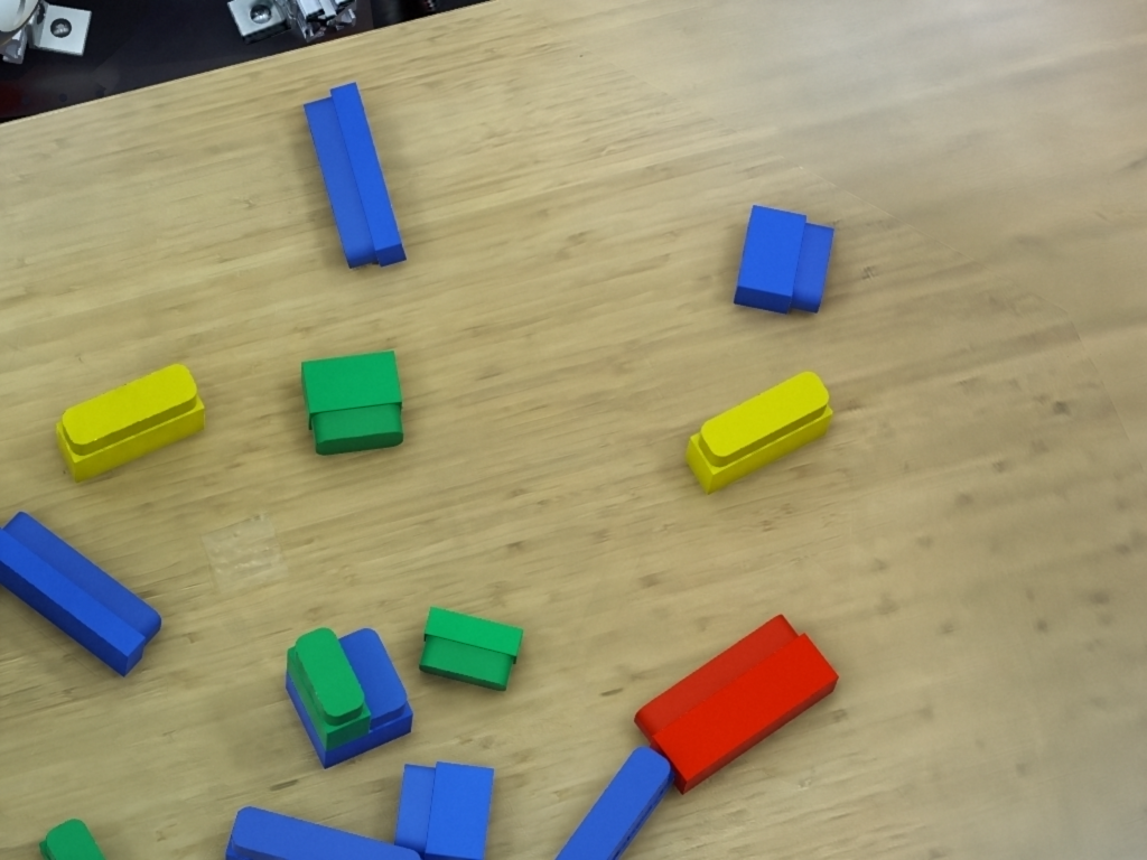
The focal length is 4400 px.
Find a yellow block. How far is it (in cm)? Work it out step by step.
Location: (734, 437)
Edge pixels: (690, 467), (828, 395)
Size in the image = √((828 − 690)² + (467 − 395)²) = 156 px
Actual size ≈ 10.8 cm
Depth = focal length × actual size ÷ size in the image = 4400 × 10.8 ÷ 156 = 304.6 cm
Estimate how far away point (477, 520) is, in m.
2.977
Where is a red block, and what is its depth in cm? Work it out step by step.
Location: (765, 685)
Edge pixels: (709, 661), (763, 740)
Size in the image = √((763 − 709)² + (740 − 661)²) = 96 px
Actual size ≈ 6.3 cm
Depth = focal length × actual size ÷ size in the image = 4400 × 6.3 ÷ 96 = 288.8 cm
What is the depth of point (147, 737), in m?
2.902
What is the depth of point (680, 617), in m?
2.961
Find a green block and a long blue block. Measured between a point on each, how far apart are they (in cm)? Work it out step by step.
Green block: pixel (358, 412), depth ≈ 296.8 cm
Long blue block: pixel (33, 563), depth ≈ 290.8 cm
Gap in the image plane ≈ 23.5 cm
Depth gap = 296.8 − 290.8 = 6.0 cm
Distance = √(gap in the image plane² + depth gap²) = √(23.5² + 6.0²) = 24.3 cm
